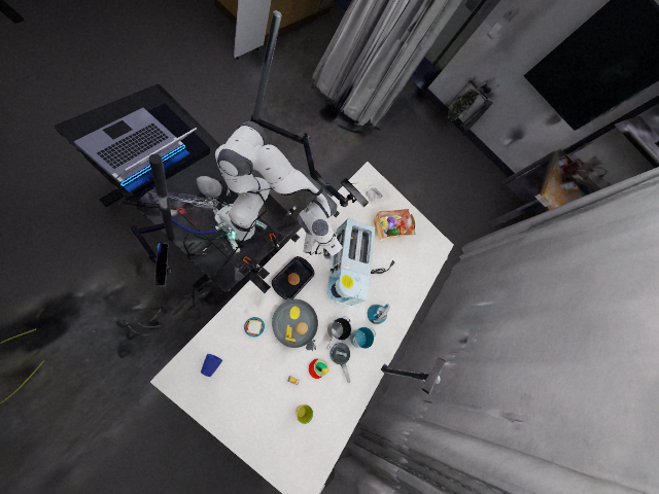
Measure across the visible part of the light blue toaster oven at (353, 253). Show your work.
True span ~ 47.4 cm
Edges: (345, 304), (358, 222)
Apparent span = sqrt((358 - 345)**2 + (304 - 222)**2) = 83 px
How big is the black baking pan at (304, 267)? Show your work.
True span ~ 25.6 cm
Edges: (277, 294), (308, 262)
Apparent span = sqrt((308 - 277)**2 + (294 - 262)**2) = 45 px
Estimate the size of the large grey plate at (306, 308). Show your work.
True span ~ 25.2 cm
Edges: (295, 298), (295, 347)
Apparent span = 347 - 298 = 49 px
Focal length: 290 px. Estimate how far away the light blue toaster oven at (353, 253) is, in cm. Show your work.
Distance from the camera = focal length * true span / apparent span = 290 * 47.4 / 83 = 165.6 cm
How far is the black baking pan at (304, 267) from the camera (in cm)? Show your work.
Distance from the camera = focal length * true span / apparent span = 290 * 25.6 / 45 = 165.0 cm
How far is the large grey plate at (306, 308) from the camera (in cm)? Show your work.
Distance from the camera = focal length * true span / apparent span = 290 * 25.2 / 49 = 149.1 cm
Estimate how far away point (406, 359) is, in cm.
245.9
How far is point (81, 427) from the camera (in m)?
1.655
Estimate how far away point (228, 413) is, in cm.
131.4
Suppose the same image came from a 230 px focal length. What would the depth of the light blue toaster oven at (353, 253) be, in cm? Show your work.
Distance from the camera = focal length * true span / apparent span = 230 * 47.4 / 83 = 131.3 cm
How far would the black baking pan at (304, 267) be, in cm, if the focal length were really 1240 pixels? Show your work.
Distance from the camera = focal length * true span / apparent span = 1240 * 25.6 / 45 = 705.4 cm
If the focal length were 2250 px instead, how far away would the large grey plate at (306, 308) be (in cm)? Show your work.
Distance from the camera = focal length * true span / apparent span = 2250 * 25.2 / 49 = 1157.1 cm
